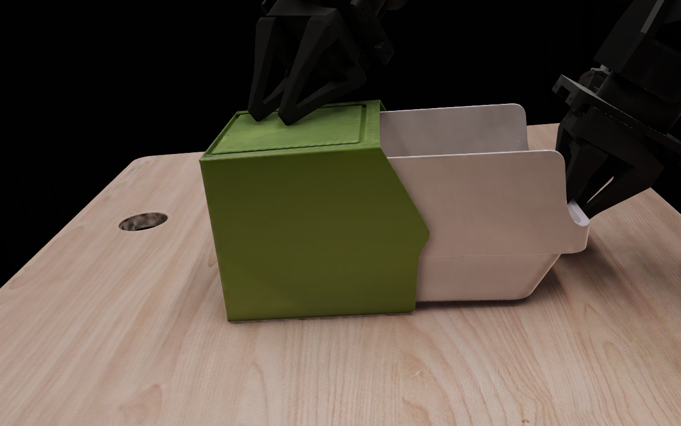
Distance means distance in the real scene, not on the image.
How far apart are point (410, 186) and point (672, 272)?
219 millimetres

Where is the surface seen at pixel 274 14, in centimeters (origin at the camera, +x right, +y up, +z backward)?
(-5.2, 15.6, -55.2)

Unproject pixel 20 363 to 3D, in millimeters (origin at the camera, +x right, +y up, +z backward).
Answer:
(-224, -105, -489)

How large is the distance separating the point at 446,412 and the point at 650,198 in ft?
1.227

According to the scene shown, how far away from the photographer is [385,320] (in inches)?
19.60

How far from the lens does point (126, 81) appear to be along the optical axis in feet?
5.885

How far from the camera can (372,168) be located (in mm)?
462

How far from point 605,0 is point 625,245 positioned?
188.0cm

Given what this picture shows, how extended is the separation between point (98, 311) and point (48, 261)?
0.442ft

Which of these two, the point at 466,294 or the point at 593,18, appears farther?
the point at 593,18

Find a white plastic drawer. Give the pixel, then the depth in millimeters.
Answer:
(482, 195), 466 millimeters

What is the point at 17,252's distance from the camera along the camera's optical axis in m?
2.053

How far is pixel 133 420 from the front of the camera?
1.367 ft

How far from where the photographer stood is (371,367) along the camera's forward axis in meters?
0.446

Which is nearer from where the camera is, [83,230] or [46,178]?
[83,230]

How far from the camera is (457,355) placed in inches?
17.69

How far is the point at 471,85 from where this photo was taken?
5.679 ft

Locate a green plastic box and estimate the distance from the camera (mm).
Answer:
[292, 226], 481 mm

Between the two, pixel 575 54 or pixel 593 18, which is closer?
pixel 575 54
